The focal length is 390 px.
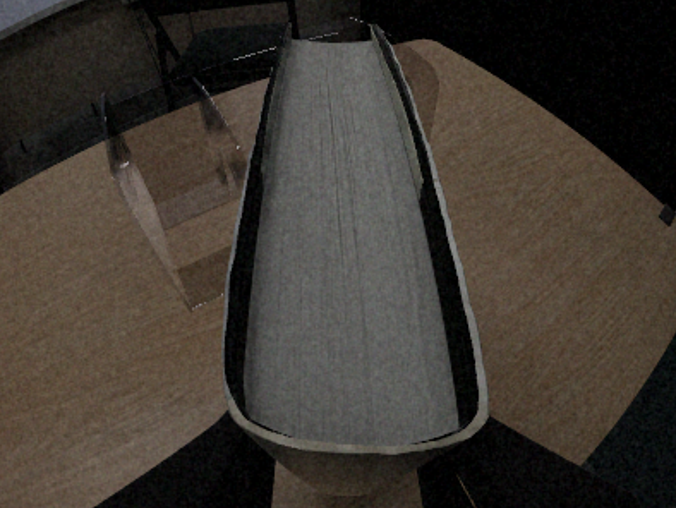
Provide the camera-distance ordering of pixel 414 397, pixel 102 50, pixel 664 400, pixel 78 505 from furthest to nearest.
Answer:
pixel 102 50, pixel 664 400, pixel 78 505, pixel 414 397

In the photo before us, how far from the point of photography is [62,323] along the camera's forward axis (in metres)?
0.295

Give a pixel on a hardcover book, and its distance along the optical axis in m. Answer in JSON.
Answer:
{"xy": [333, 227], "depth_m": 0.077}

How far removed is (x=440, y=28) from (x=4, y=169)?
6.845ft

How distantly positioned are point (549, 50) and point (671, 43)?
0.495 m

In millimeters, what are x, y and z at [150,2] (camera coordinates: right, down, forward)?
(-522, -678, 813)

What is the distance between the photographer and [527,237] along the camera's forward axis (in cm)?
35.3

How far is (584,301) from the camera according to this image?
0.309 m

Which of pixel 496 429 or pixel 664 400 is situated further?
pixel 664 400

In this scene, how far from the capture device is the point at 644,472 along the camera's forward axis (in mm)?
694

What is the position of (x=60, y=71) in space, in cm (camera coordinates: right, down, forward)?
(-109.3, -69.2, 111.9)

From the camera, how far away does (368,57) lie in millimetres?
127

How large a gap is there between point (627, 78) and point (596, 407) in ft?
4.440

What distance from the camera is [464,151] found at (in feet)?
1.404

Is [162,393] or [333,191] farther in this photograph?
[162,393]

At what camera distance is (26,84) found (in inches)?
41.57

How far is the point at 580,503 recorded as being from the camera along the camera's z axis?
39mm

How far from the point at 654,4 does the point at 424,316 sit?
147.6cm
